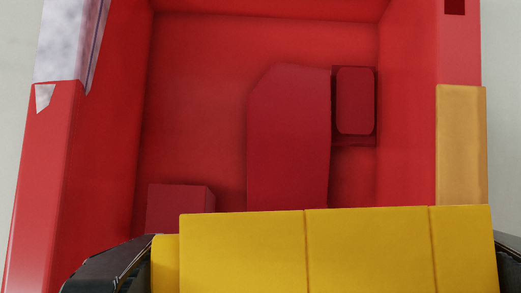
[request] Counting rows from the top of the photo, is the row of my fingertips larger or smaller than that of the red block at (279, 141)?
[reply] Larger
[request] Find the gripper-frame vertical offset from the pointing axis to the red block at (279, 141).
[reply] Down: 0.030 metres
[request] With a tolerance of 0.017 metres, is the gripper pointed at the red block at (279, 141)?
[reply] No
